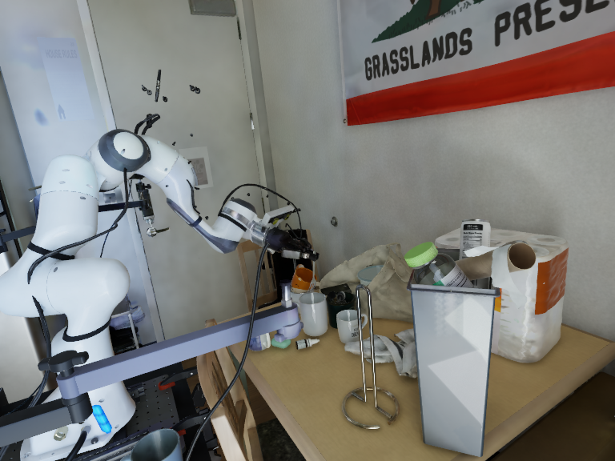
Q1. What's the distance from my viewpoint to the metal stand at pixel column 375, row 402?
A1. 832 mm

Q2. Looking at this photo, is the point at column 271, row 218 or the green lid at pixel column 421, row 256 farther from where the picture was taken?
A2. the point at column 271, row 218

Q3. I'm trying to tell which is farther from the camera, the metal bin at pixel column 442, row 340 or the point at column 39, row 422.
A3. the metal bin at pixel column 442, row 340

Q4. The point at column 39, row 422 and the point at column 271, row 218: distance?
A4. 828 mm

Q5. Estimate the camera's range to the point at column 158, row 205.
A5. 2444 mm

